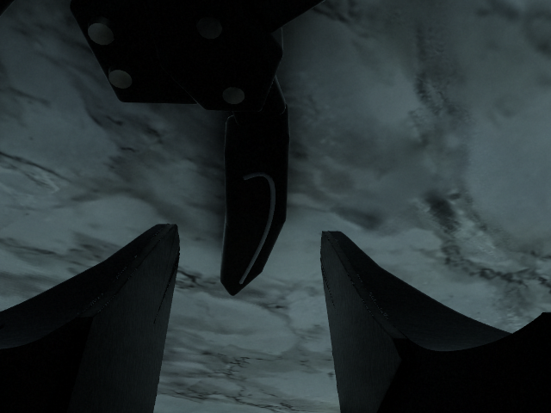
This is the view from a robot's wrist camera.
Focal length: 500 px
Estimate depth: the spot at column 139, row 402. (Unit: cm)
11.3 cm.

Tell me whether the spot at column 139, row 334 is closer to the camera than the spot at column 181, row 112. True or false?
True.

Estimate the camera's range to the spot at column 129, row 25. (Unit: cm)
10.4 cm.

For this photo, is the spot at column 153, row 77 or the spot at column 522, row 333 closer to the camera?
The spot at column 522, row 333.

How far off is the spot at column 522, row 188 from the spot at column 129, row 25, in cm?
13.8 cm.

